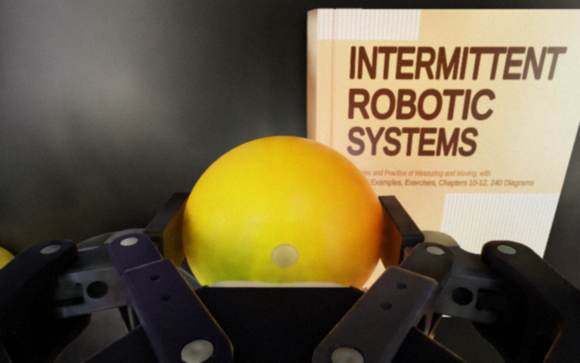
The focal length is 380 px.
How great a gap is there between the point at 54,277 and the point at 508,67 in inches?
11.08

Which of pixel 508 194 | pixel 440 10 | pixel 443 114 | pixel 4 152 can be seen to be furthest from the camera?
pixel 4 152

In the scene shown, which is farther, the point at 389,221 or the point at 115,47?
the point at 115,47

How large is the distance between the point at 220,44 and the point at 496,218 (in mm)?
255

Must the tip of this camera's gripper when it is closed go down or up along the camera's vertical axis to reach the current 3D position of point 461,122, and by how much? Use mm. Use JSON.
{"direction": "up", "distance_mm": 54}

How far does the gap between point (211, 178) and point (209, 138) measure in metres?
0.196

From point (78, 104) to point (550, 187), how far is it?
14.96 inches

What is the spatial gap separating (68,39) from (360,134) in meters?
0.237

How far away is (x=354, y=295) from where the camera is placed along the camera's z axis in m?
0.089

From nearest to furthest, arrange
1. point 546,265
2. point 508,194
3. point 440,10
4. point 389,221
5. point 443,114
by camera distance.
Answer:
1. point 546,265
2. point 389,221
3. point 440,10
4. point 443,114
5. point 508,194

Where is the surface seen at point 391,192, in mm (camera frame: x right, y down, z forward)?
(78, 8, 293)

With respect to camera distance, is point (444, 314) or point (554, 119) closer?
point (444, 314)

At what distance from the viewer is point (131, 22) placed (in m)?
0.292

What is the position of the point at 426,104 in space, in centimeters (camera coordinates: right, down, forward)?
(9.6, -5.4, 26.8)

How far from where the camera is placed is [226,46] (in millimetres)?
297

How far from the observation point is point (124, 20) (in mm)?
291

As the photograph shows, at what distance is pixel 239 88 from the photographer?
30.9cm

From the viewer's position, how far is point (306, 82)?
30.6 cm

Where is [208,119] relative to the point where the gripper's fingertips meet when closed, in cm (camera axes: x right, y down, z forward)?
(-6.6, -6.3, 15.0)

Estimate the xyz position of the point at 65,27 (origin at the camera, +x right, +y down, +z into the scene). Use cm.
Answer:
(-17.3, -11.8, 29.4)

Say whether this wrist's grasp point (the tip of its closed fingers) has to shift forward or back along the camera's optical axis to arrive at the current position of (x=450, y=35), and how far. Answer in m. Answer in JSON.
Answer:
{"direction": "forward", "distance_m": 0.082}

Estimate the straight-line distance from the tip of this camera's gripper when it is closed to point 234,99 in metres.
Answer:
0.169

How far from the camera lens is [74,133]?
0.324 meters

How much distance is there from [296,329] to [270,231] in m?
0.045

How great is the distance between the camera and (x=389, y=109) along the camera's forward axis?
26.9 centimetres

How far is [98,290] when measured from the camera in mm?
113

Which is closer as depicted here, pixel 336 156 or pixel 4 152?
pixel 336 156
